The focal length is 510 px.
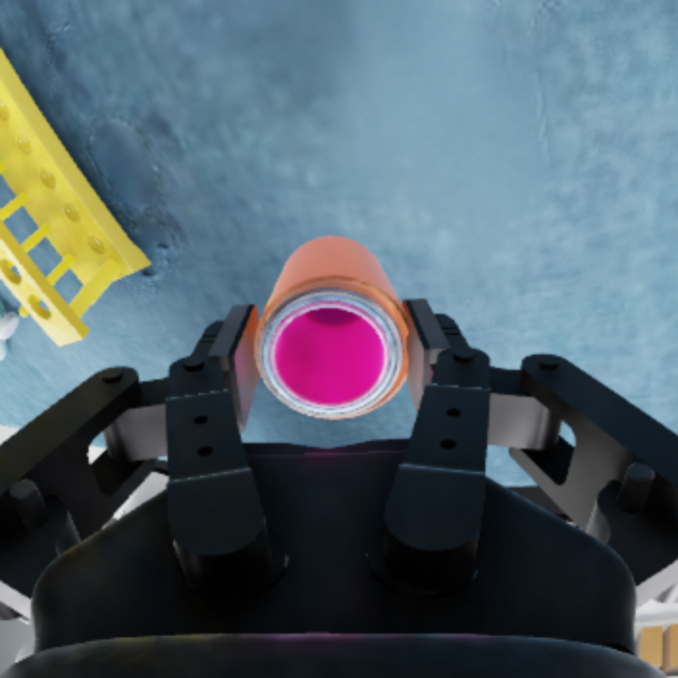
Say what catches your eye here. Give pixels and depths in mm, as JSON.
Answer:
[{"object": "yellow test tube rack", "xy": [54, 189], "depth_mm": 324}, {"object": "pink cup", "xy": [334, 336], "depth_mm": 179}]

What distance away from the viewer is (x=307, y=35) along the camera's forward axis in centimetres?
22.2

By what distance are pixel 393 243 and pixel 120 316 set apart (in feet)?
0.893

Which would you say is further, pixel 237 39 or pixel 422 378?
pixel 237 39

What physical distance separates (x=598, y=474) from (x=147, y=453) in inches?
3.75

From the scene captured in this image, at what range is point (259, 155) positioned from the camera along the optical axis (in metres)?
0.281

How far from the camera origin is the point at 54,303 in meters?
0.299

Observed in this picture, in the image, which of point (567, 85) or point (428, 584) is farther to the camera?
point (567, 85)

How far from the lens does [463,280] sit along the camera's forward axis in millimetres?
308

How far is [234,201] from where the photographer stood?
310 mm

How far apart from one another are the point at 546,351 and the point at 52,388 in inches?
23.43

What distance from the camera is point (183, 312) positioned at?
1.329 feet

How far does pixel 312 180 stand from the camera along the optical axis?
0.284 meters

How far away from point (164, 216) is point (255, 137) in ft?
0.332

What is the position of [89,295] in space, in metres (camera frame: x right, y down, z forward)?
(-0.180, -0.027, 0.337)

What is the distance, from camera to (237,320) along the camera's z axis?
13.8 centimetres

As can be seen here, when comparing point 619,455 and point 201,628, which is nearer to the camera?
point 201,628

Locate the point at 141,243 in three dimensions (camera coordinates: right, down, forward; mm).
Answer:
(-150, -69, 361)
